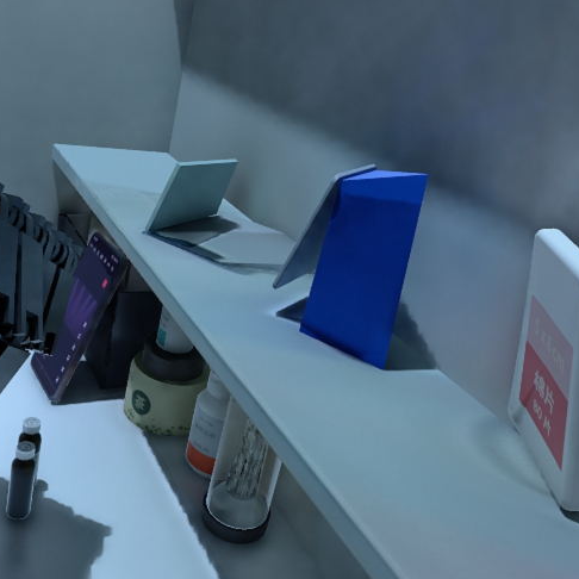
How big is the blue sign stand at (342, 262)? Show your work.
Actual size ≈ 12.2 cm
Endpoints: (324, 342), (365, 167)
Size in pixels = √((365 - 324)² + (342 - 167)²) = 180 px
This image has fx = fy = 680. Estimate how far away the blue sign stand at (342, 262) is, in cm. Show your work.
Depth = focal length · actual size / size in pixels = 680 · 12.2 / 180 = 46.1 cm
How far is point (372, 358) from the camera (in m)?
0.44
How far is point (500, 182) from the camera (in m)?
0.41
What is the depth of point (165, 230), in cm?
59.1
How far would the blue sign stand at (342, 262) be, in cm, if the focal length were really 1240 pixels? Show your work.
Depth = focal length · actual size / size in pixels = 1240 · 12.2 / 180 = 84.0 cm
